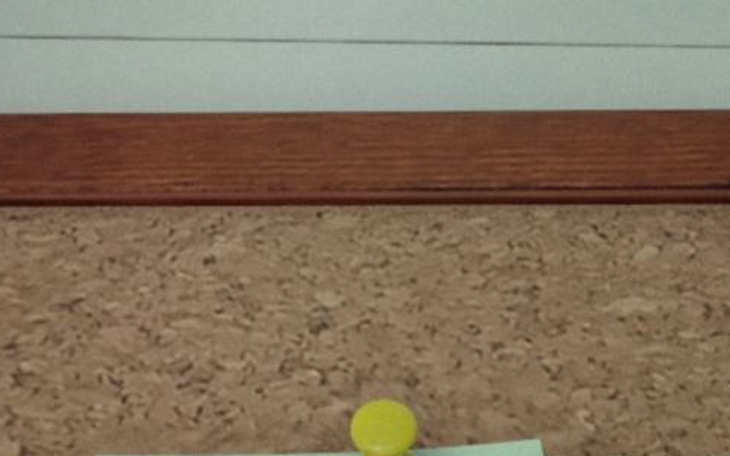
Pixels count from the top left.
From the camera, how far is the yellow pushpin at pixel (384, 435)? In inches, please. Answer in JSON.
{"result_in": 4.4}
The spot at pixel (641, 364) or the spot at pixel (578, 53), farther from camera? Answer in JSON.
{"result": "spot at pixel (578, 53)"}
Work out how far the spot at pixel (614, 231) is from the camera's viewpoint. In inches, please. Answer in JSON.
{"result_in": 5.9}
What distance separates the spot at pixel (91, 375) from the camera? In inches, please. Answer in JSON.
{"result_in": 5.2}
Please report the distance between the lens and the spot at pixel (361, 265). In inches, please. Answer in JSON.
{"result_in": 5.7}
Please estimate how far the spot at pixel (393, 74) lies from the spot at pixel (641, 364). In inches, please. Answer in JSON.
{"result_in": 3.3}
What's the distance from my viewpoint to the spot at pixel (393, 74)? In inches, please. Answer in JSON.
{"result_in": 7.8}
